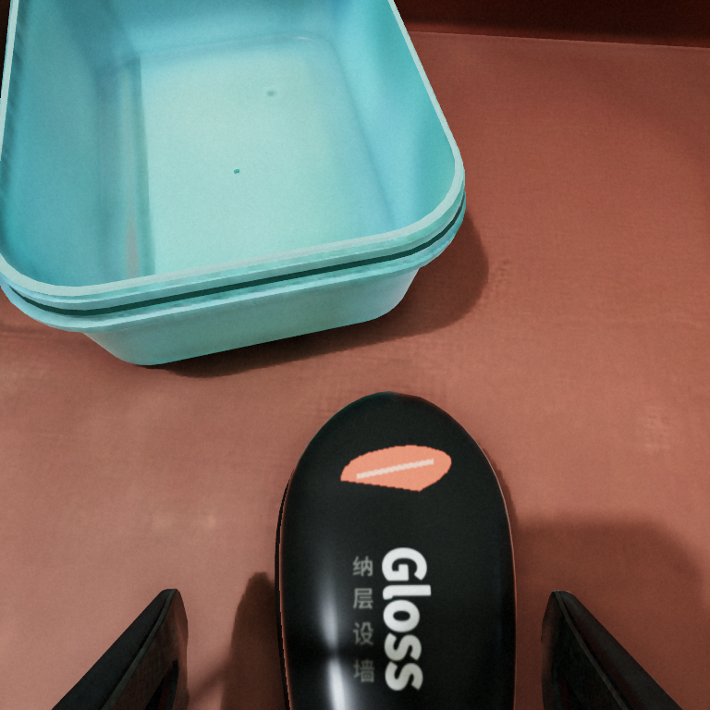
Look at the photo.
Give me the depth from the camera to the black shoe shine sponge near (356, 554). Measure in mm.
107
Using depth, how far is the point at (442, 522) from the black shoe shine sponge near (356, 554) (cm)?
1.9
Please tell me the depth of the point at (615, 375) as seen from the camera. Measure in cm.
16.3
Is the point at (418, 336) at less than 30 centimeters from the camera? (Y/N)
Y.
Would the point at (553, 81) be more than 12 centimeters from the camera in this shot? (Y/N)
Y.
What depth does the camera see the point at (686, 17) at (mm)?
224
